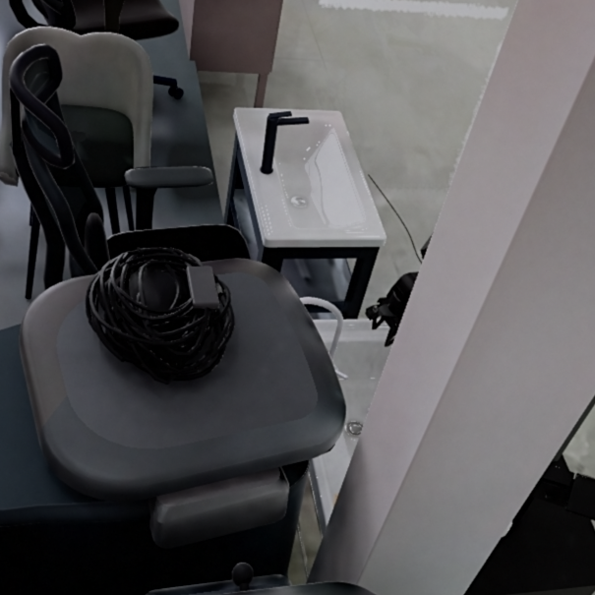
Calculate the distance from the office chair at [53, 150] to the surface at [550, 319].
1.25 metres.
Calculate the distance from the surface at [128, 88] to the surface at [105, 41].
0.16 metres.
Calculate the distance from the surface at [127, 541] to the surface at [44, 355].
0.37 metres.
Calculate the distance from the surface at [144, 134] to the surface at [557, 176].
2.06 metres.
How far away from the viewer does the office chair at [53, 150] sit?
1.99 metres.
